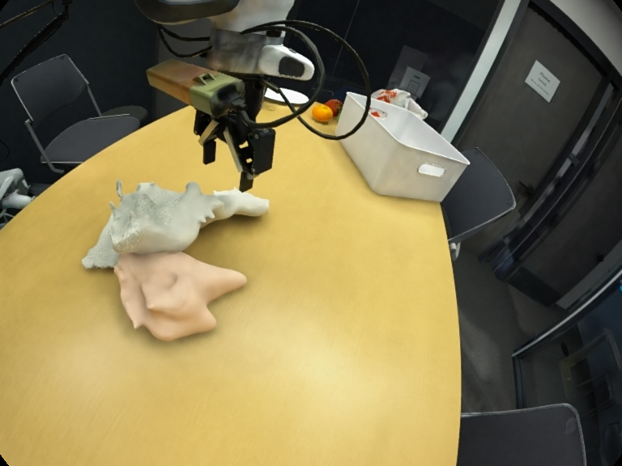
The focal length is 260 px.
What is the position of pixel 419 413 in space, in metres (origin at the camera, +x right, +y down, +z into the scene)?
(0.156, 0.261, 0.296)

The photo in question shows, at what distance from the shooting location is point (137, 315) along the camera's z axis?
0.254 meters

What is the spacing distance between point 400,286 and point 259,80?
40.9 centimetres

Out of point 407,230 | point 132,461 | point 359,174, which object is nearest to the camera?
point 132,461

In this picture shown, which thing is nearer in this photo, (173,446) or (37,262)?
(173,446)

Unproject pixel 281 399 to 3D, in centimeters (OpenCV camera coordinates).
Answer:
(-3.6, 20.5, 27.8)

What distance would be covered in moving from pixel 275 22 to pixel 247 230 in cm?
34.1

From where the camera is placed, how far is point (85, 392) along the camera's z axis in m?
0.193

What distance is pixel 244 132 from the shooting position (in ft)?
1.013

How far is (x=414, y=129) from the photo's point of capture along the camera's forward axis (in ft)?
2.870

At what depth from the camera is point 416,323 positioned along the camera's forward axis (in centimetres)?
41.3

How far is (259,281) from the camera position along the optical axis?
0.393 metres

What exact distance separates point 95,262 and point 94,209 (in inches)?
5.78

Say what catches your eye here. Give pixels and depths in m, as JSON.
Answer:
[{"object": "white storage box", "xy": [381, 145], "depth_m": 0.624}, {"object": "chair", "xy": [87, 136], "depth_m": 0.895}, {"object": "light grey cloth", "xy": [172, 224], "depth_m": 0.282}]

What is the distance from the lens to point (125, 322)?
0.915ft

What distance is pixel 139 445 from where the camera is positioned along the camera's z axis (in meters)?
0.181

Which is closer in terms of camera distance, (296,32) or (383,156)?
(296,32)

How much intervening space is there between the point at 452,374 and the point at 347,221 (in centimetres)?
36.9
